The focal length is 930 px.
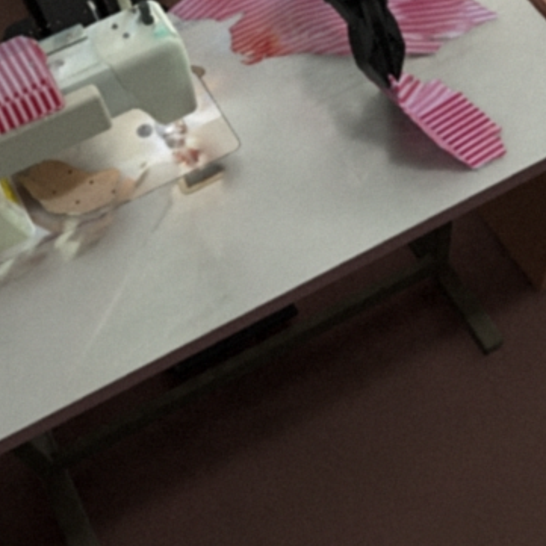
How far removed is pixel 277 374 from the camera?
6.611ft

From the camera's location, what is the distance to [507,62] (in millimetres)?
1414

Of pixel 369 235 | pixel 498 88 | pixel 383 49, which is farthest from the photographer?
pixel 498 88

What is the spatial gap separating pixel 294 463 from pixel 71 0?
1.028m

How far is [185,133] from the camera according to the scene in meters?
1.418

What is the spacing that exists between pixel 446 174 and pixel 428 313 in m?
0.750

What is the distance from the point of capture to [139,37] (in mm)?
1217

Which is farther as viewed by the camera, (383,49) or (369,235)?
(369,235)

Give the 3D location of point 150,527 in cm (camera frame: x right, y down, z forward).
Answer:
(-24.5, 51.1, 189.4)

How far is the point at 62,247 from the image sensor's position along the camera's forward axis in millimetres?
1348

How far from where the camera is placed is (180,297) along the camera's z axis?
128.9 cm

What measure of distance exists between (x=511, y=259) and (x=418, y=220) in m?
0.847

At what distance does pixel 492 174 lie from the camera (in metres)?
1.323

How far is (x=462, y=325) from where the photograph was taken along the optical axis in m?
2.017

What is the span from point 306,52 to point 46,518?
1.094m

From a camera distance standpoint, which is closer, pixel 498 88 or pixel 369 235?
pixel 369 235

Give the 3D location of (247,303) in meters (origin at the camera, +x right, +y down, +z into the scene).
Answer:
(-0.034, 0.041, 1.272)

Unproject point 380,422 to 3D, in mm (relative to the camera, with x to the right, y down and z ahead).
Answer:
(225, 314, 1937)

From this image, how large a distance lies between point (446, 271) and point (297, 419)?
0.462 meters

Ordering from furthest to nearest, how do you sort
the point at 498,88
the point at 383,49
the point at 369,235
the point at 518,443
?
the point at 518,443, the point at 498,88, the point at 369,235, the point at 383,49

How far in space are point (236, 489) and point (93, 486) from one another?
0.981ft

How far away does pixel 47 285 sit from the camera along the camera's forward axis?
132.2 centimetres
